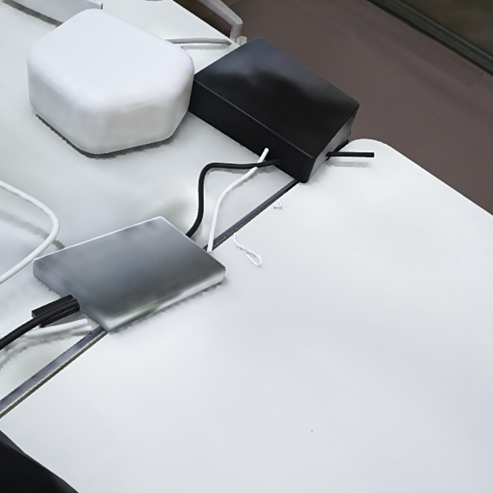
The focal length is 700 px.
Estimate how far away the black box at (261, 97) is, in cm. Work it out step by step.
True span ≈ 15.1 cm
Edge pixels: (209, 64), (337, 145)
Span in the image = sqrt((337 - 209)^2 + (145 - 64)^2) = 151 px
Distance = focal length * true span / span in the image = 700 * 15.1 / 151 = 70.0 cm
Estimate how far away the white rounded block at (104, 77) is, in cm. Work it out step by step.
True span ≈ 14.7 cm
Edge pixels: (27, 77), (193, 77)
Span in the image = 193 - 27 = 166 px
Distance = focal length * true span / span in the image = 700 * 14.7 / 166 = 62.0 cm
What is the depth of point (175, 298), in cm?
54.7
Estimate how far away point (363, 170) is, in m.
0.71
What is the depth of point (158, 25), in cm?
79.2
